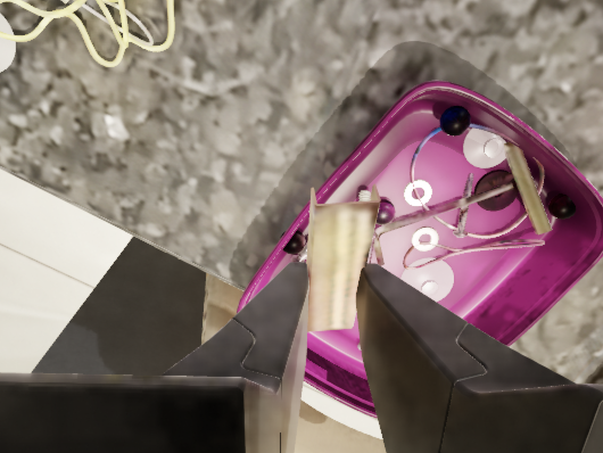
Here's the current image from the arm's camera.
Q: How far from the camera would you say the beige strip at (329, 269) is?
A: 10.3 centimeters
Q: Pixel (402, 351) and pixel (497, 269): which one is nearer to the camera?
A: pixel (402, 351)
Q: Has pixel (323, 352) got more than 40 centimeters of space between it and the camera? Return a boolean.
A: false
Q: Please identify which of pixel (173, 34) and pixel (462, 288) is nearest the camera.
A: pixel (173, 34)
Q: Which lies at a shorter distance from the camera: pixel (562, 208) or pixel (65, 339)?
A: pixel (562, 208)
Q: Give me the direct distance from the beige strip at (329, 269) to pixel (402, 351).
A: 3.0 centimeters
